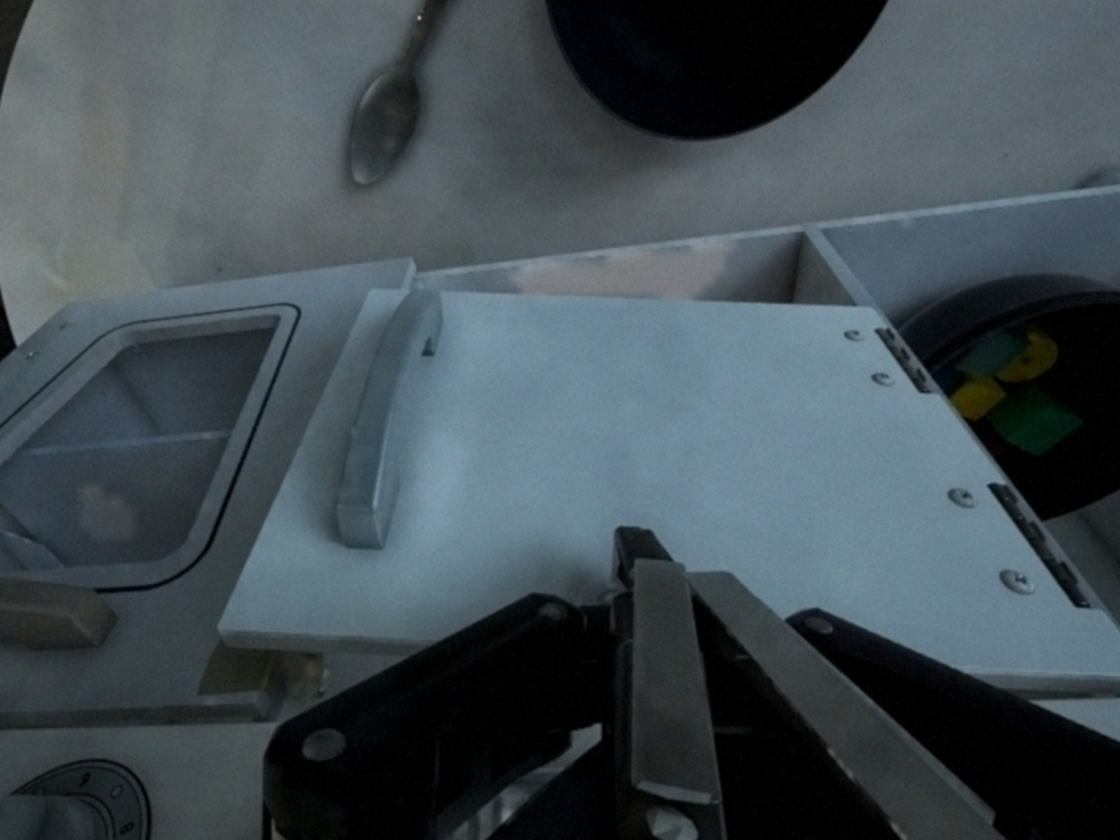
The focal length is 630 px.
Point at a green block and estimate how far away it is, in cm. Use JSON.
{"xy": [1032, 408], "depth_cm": 40.1}
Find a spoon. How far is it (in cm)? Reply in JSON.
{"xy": [372, 126], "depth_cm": 42.0}
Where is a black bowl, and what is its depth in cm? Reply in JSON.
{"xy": [922, 334], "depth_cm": 37.1}
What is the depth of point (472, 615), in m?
0.169
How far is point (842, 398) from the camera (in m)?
0.244
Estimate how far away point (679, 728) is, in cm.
7.5
